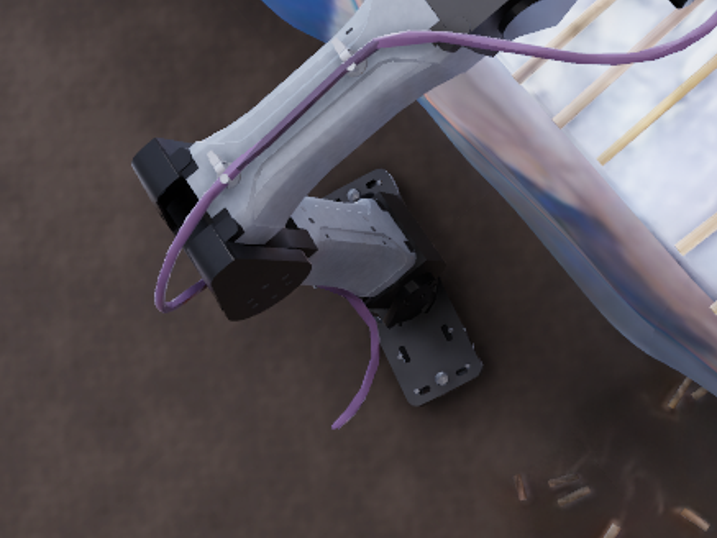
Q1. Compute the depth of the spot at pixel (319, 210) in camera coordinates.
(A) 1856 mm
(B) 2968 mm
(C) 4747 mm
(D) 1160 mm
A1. D

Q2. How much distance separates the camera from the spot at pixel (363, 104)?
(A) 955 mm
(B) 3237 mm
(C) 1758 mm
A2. A

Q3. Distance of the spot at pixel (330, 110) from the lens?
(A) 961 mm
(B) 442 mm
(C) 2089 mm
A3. A

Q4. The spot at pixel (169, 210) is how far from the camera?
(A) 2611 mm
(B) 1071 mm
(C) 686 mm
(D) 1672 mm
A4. B

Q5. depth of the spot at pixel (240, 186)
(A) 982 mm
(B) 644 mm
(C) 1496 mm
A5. A

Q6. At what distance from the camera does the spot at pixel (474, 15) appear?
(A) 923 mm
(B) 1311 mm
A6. A

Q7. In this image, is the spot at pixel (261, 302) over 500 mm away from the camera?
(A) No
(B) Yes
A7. B

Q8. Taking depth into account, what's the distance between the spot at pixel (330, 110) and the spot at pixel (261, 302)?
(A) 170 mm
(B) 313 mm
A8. A

